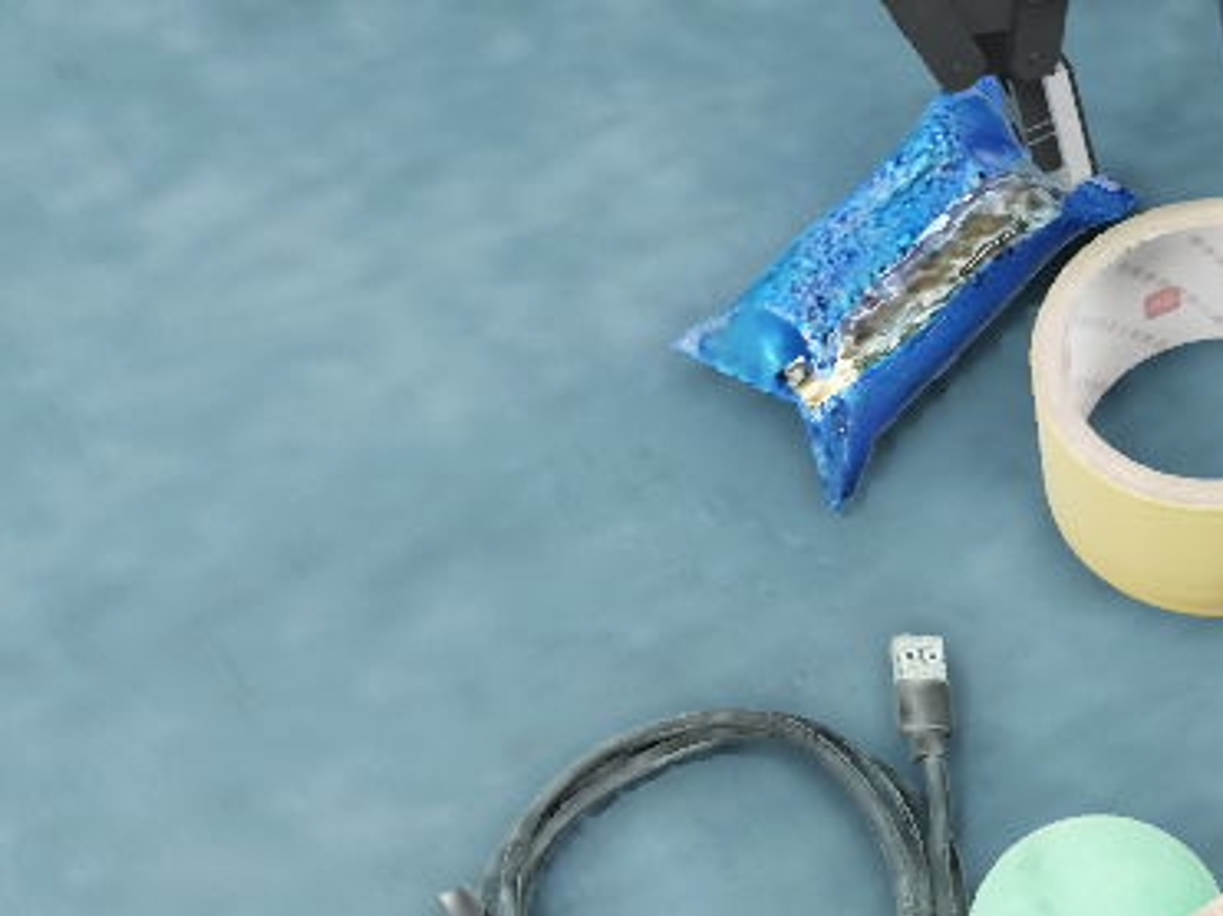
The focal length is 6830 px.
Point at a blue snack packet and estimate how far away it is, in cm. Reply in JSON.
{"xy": [845, 294], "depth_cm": 170.9}
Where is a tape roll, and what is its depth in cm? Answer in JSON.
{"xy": [1132, 525], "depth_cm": 167.0}
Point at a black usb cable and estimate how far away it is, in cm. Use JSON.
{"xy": [710, 729], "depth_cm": 168.0}
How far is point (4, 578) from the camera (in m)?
1.73
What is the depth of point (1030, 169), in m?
1.74
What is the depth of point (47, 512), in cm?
173.6
